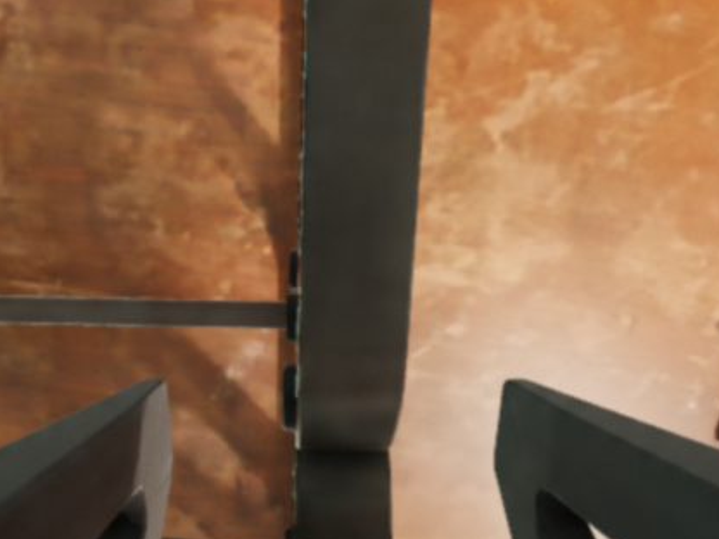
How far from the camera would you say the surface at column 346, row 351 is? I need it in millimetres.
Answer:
130
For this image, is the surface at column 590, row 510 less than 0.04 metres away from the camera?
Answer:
no
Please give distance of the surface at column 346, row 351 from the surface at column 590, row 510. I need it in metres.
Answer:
0.070
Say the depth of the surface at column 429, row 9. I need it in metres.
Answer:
0.113
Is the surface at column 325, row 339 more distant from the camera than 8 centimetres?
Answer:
yes
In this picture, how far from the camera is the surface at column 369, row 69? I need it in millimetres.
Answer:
114
